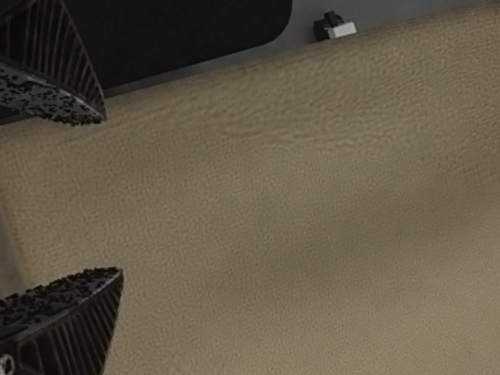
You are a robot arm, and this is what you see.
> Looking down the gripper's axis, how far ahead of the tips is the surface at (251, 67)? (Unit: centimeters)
9.3 centimeters.
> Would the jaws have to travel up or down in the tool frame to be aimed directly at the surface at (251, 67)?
Shift up.
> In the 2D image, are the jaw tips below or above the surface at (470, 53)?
In the 2D image, the jaw tips are below the surface at (470, 53).
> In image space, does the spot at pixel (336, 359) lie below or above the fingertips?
In the frame, the spot at pixel (336, 359) is below the fingertips.
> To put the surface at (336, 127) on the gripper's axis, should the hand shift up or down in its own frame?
The gripper should go up.
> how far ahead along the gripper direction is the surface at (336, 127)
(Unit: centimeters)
Something like 12.1 centimeters.
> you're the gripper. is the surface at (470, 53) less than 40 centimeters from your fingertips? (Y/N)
Y.
